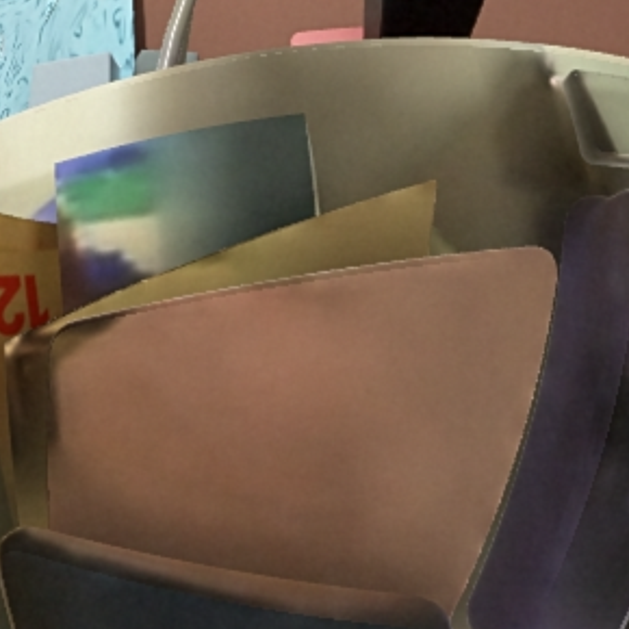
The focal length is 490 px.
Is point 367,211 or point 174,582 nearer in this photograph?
point 174,582

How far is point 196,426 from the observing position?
0.197 feet

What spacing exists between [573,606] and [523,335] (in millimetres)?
70

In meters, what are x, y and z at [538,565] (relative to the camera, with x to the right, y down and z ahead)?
(0.050, 0.047, 0.086)

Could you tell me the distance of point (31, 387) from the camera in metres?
0.08

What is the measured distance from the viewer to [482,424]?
56 millimetres

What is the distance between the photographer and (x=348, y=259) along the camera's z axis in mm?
73

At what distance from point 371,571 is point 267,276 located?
4.4cm

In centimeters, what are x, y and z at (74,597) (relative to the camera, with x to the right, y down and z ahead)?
(-3.0, 3.6, 5.0)

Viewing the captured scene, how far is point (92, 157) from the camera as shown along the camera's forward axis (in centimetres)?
9.4

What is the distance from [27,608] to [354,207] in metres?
0.08

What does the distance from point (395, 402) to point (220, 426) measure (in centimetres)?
2.2

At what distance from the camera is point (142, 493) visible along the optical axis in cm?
6.1

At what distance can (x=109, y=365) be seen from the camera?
61 millimetres

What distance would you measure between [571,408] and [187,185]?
0.09m

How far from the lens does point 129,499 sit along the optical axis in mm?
61

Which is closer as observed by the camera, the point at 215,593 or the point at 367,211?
the point at 215,593

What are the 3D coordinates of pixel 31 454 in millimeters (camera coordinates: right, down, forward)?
(-52, 25, 76)

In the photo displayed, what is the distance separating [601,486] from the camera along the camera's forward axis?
0.272ft

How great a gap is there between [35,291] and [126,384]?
0.188 ft
